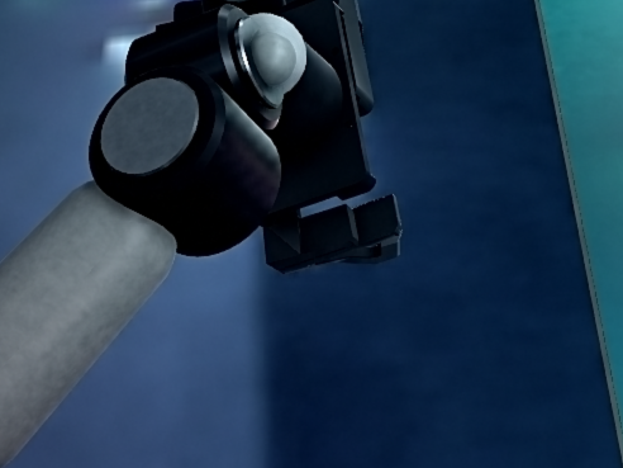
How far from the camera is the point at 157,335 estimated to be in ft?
7.845

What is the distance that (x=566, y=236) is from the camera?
2421 millimetres

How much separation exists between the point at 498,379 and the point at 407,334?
123 millimetres

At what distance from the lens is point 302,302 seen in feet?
7.873

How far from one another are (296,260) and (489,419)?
49.18 inches

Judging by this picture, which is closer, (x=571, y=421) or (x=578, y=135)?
(x=578, y=135)

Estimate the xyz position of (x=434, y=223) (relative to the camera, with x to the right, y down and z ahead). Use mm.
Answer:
(143, -12, 2462)

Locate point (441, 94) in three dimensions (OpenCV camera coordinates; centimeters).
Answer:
(16.0, -17.2, 261.8)

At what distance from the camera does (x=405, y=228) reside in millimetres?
2462

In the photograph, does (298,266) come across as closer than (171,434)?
Yes

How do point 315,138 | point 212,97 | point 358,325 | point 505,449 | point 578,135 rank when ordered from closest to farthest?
point 212,97
point 315,138
point 578,135
point 505,449
point 358,325

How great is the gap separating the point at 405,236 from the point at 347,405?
0.257 m

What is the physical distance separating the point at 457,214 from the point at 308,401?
0.318 m

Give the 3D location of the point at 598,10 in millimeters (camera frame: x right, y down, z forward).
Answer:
(207, -161, 1533)

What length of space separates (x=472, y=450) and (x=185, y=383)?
13.17 inches

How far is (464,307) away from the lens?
236.4 cm

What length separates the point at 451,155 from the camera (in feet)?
8.331

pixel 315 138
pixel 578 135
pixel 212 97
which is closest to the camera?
pixel 212 97

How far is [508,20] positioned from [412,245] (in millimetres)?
407

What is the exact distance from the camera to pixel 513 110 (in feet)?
8.468

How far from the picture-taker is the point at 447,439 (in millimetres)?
2235

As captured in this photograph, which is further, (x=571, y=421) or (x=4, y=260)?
(x=571, y=421)

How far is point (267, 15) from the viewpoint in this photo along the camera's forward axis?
96.9 cm
